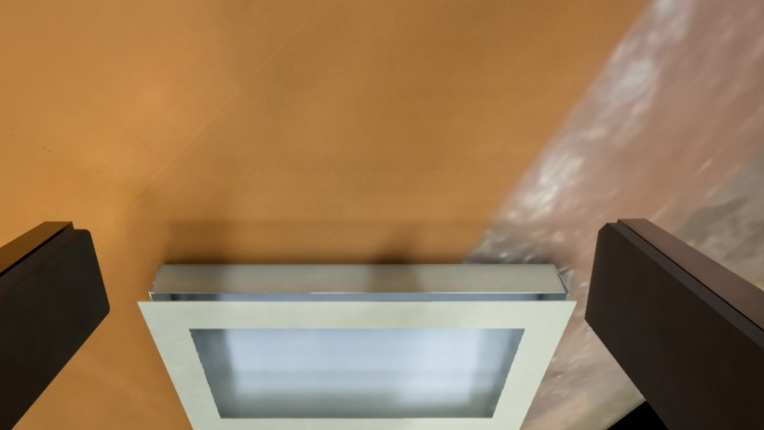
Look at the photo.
the surface at (x=729, y=97) forward separation from the fingertips along the approach axis	2.8 in
Up/down (gripper camera) from the gripper axis to the surface at (x=729, y=97)	up
fingertips to the surface at (x=117, y=301)	5.3 in
the surface at (x=729, y=97) left-right relation to gripper	right
